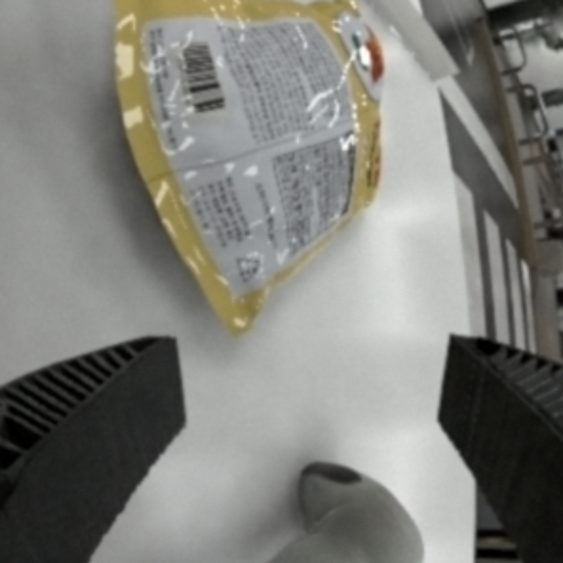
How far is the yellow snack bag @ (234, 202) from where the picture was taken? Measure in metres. 0.197 m
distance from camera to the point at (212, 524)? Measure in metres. 0.199 m
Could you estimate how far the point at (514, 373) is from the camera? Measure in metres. 0.081 m
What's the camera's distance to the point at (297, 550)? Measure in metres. 0.185 m
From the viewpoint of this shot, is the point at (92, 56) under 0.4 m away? yes
